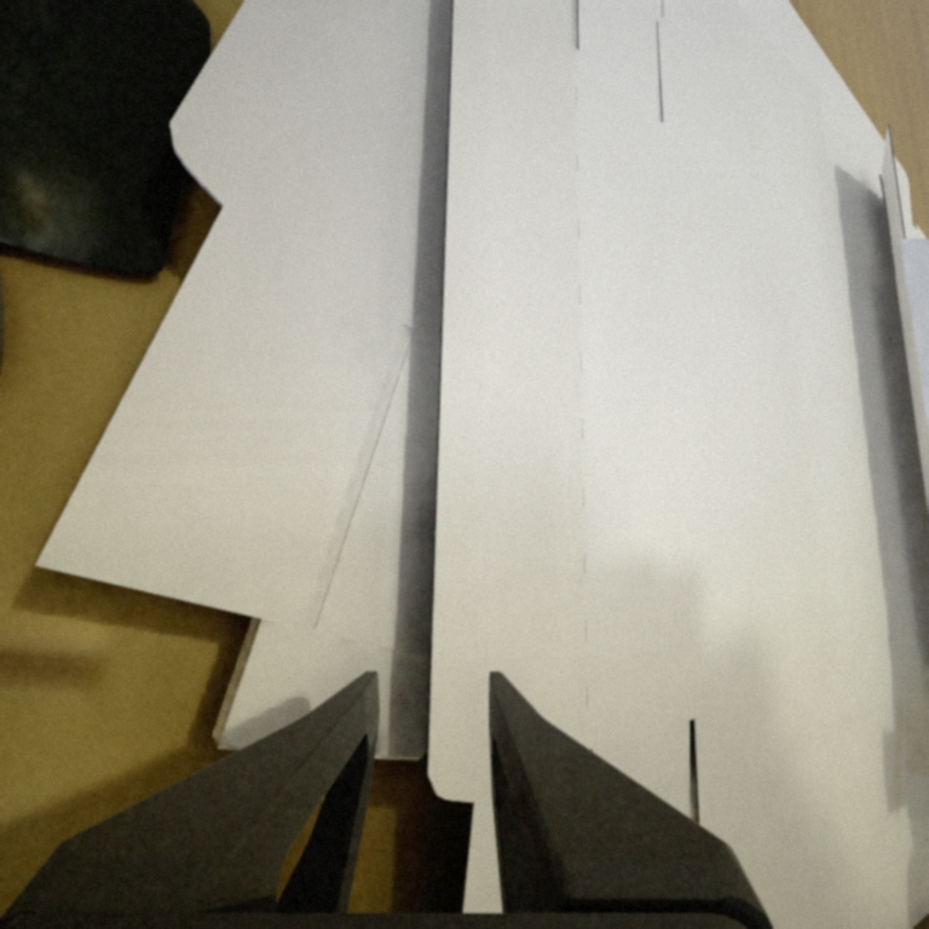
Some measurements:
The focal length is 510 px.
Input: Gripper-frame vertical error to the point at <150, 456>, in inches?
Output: 2.2 inches up
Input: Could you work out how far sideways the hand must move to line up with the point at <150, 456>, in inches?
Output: 2.8 inches left
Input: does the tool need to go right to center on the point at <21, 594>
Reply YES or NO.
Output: NO
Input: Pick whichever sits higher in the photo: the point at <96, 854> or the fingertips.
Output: The fingertips
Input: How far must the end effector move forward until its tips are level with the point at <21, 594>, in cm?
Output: Approximately 1.5 centimetres
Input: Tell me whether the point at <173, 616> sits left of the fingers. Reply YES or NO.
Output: YES
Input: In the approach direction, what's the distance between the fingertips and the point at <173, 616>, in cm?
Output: Approximately 3.0 centimetres
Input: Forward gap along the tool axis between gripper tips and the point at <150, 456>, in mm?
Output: Approximately 15 millimetres
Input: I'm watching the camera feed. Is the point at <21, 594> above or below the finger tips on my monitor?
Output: Above
